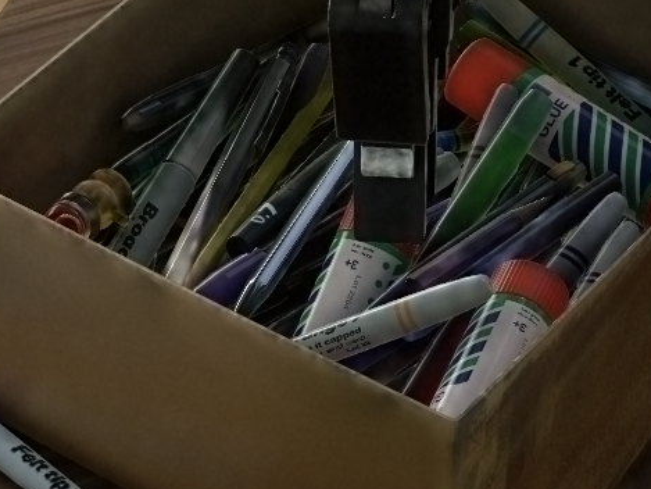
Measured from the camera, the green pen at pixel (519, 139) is 48 inches away.
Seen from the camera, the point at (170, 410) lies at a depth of 45 inches.
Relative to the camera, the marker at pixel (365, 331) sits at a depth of 45 inches.
